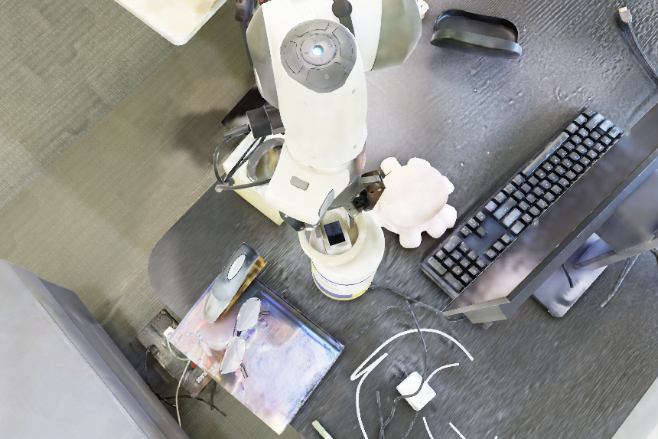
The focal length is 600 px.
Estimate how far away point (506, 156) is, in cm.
111.6
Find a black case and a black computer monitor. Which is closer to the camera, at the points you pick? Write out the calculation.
Black case: at (451, 31), depth: about 109.3 cm
Black computer monitor: at (648, 207), depth: about 81.3 cm
Compare the depths: 81.3 < 109.3
Closer to the camera: black computer monitor
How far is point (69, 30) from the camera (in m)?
2.074
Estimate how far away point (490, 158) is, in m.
1.116
